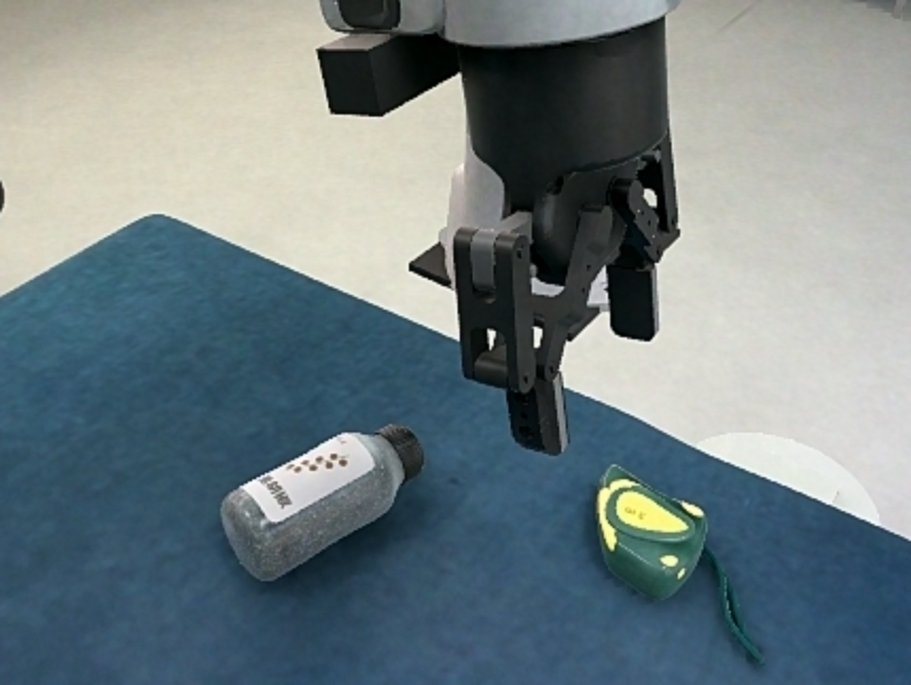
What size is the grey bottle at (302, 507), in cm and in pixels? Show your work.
Real size ≈ 11.4 cm
Edges: (233, 547), (396, 454)
Apparent size = sqrt((396 - 233)^2 + (547 - 454)^2) = 188 px
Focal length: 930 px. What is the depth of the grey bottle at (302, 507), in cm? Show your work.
Distance = focal length * real size / apparent size = 930 * 11.4 / 188 = 56.4 cm
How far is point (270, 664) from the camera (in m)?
0.530
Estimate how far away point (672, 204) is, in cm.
42.5
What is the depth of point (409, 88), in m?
0.357
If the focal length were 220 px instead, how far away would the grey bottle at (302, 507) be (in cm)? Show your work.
Distance = focal length * real size / apparent size = 220 * 11.4 / 188 = 13.3 cm
